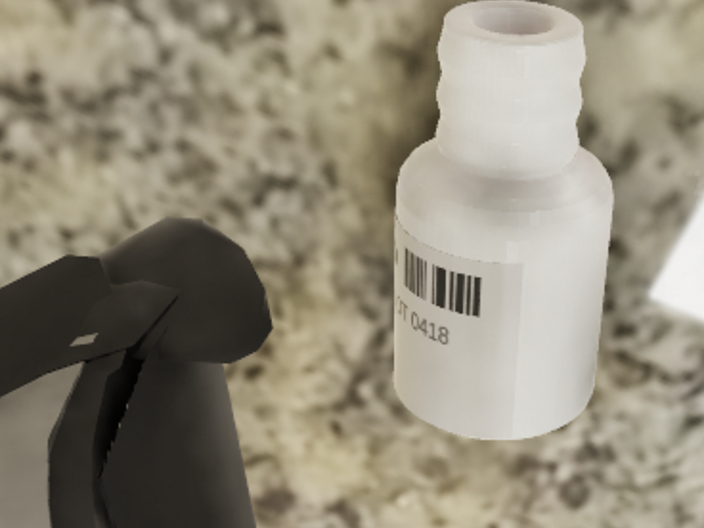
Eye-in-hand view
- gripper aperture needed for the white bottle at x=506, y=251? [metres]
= 0.031
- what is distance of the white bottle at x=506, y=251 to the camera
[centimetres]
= 19.1
